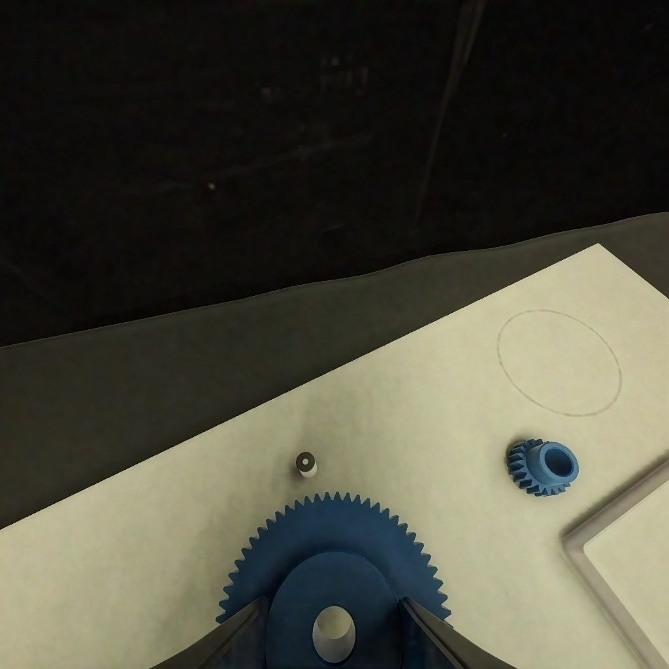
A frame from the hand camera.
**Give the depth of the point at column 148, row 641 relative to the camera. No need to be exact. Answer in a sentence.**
The camera depth at the point at column 148, row 641 is 12 cm.

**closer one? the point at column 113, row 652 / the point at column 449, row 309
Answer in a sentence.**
Looking at the point at column 113, row 652 and the point at column 449, row 309, the camera sits closer to the point at column 113, row 652.

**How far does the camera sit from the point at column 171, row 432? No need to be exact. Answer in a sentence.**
The distance from the camera to the point at column 171, row 432 is 16 cm.

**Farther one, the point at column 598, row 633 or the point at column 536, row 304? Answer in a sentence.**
Checking the point at column 598, row 633 against the point at column 536, row 304, the farther from the camera turns out to be the point at column 536, row 304.

